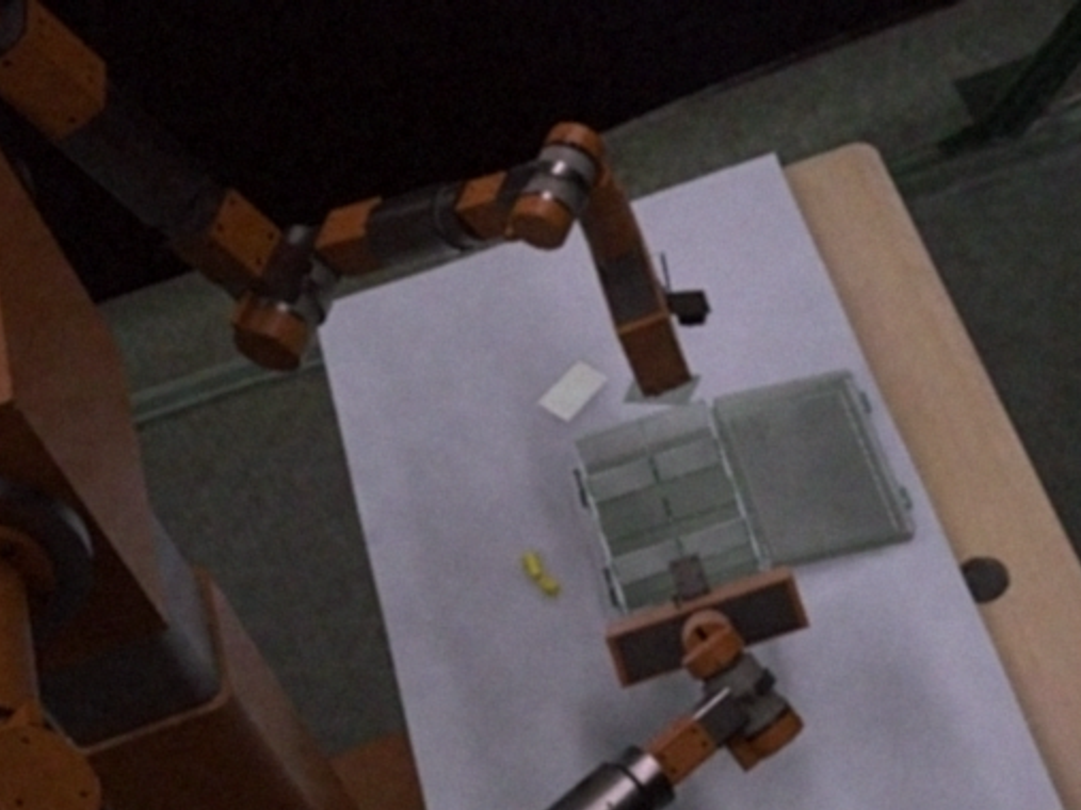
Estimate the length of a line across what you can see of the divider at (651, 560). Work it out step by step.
Real size ≈ 5.8 cm
Edges: (616, 572), (677, 552)
Apparent size = √((677 − 616)² + (572 − 552)²) = 64 px
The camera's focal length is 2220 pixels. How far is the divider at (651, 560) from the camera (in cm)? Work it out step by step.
Depth = focal length × real size / apparent size = 2220 × 5.8 / 64 = 201.2 cm
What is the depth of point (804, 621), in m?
1.765
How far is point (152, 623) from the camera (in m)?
1.496
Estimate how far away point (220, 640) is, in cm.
173.3
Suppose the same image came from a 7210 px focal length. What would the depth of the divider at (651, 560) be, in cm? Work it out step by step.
Depth = focal length × real size / apparent size = 7210 × 5.8 / 64 = 653.4 cm
